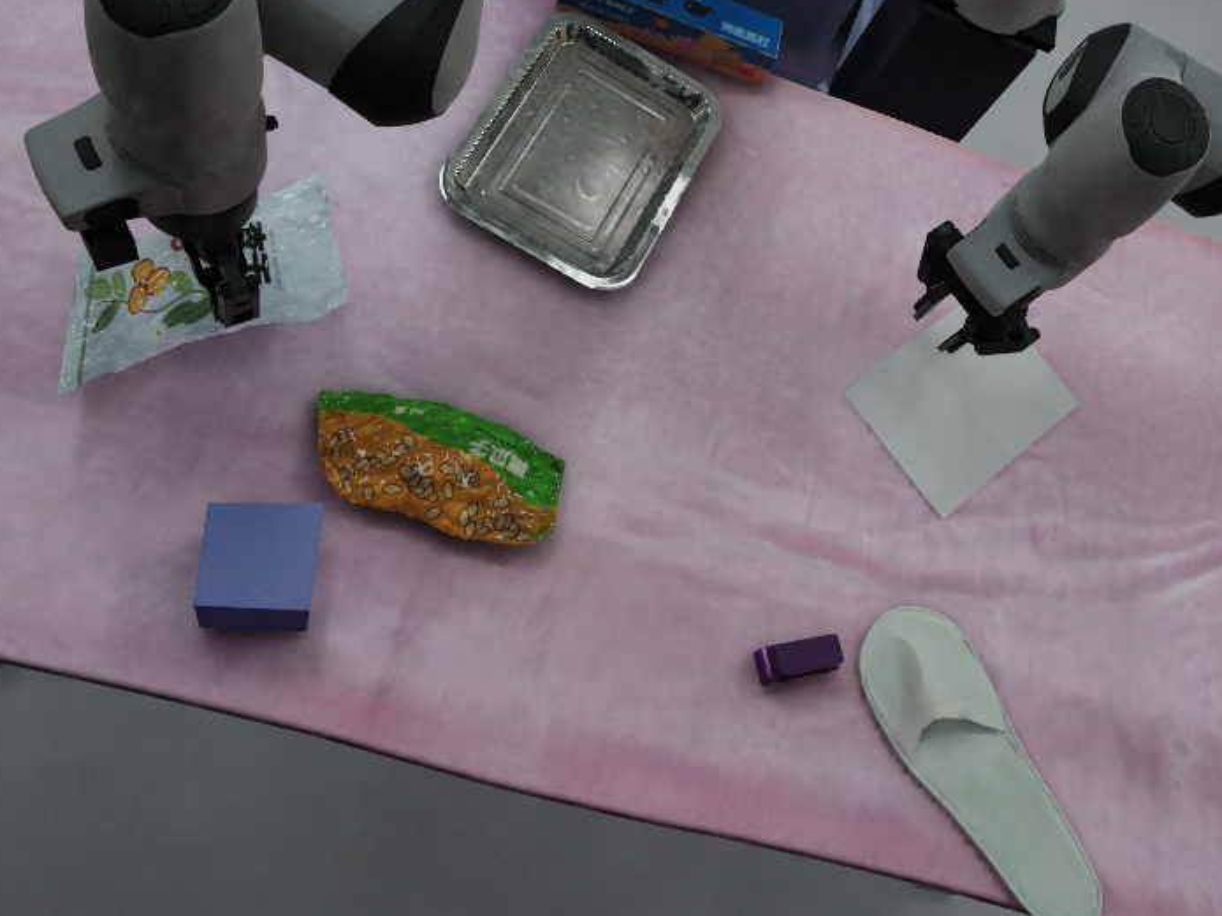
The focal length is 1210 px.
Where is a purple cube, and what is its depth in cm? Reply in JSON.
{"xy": [268, 549], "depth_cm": 84.1}
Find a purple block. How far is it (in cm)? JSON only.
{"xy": [820, 654], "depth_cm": 98.2}
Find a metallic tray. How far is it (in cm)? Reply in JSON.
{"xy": [567, 160], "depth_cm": 110.9}
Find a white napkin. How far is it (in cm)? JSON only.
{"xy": [959, 424], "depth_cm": 115.0}
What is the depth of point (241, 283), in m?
0.81
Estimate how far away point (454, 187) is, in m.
1.05
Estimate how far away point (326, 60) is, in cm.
69.3
